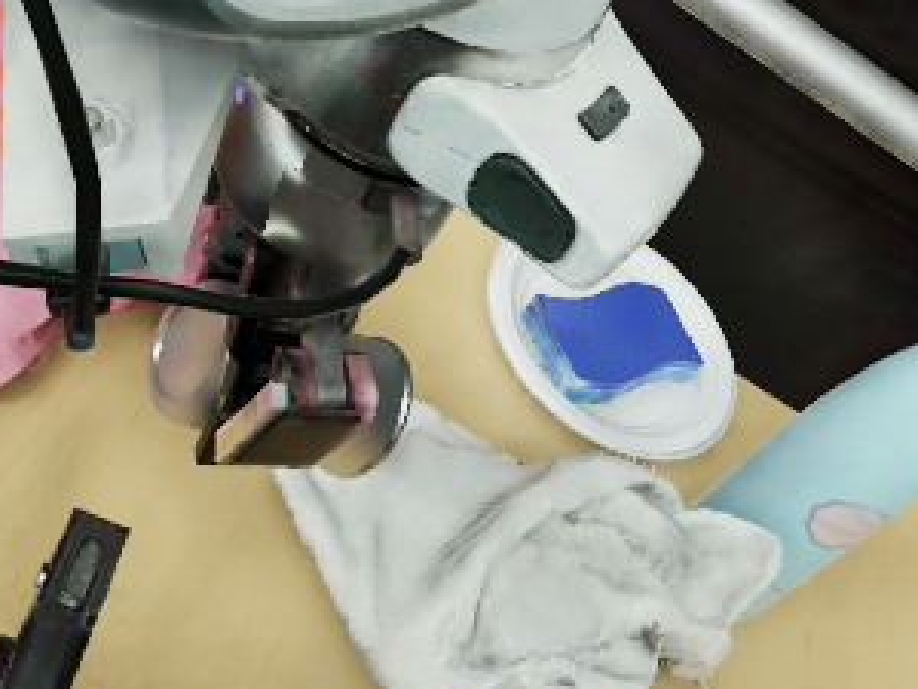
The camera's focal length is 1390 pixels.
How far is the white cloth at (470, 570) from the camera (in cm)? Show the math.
True size ≈ 21.7 cm
Endpoints: (294, 523), (731, 642)
Size in the image = √((731 - 294)² + (642 - 523)²) = 453 px
Distance from the camera = focal length × true size / size in the image = 1390 × 21.7 / 453 = 66.6 cm
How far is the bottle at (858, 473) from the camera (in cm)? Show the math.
True size ≈ 6.5 cm
Endpoints: (809, 407), (891, 517)
Size in the image = √((891 - 809)² + (517 - 407)²) = 137 px
Distance from the camera = focal length × true size / size in the image = 1390 × 6.5 / 137 = 65.9 cm
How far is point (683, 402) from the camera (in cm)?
84.1
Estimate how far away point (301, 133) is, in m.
0.369
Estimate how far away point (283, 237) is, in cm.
39.7
